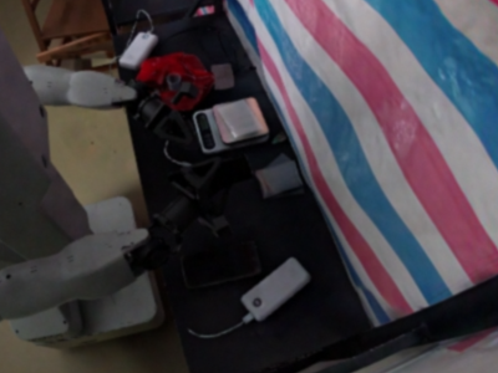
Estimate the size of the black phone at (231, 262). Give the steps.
Actual span: about 17.1 cm
Endpoints: (183, 273), (258, 257)
Span in pixels = sqrt((258 - 183)^2 + (273 - 257)^2) = 77 px
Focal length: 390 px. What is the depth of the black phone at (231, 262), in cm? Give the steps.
Distance = focal length * actual span / span in pixels = 390 * 17.1 / 77 = 86.6 cm
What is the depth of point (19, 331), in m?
1.086
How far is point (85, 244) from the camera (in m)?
0.682
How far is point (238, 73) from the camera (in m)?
1.144
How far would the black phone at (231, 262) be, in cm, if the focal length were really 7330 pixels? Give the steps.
Distance = focal length * actual span / span in pixels = 7330 * 17.1 / 77 = 1627.8 cm
